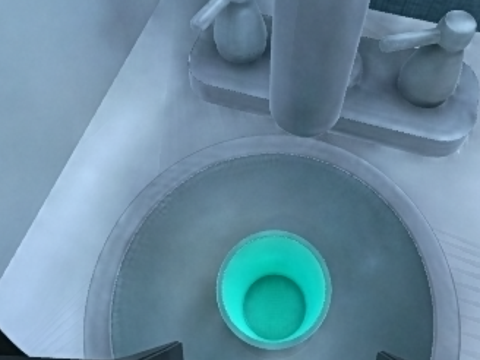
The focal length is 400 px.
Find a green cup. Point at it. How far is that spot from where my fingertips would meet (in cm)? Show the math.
Where the fingertips would meet: pixel (278, 355), depth ≈ 15.0 cm
Green cup: pixel (270, 277), depth ≈ 23.3 cm
Ahead = object depth - fingertip depth = 23.3 - 15.0 = 8.3 cm
Right of the fingertips ≈ -0.5 cm
Down from the fingertips ≈ -0.5 cm
Straight-line distance = sqrt(ahead^2 + right^2 + down^2) = sqrt(8.3^2 + (-0.5)^2 + (-0.5)^2) = 8.3 cm
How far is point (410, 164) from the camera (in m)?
0.203
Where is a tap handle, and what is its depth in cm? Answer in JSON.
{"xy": [416, 84], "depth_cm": 19.0}
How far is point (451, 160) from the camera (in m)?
0.205
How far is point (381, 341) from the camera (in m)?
0.200
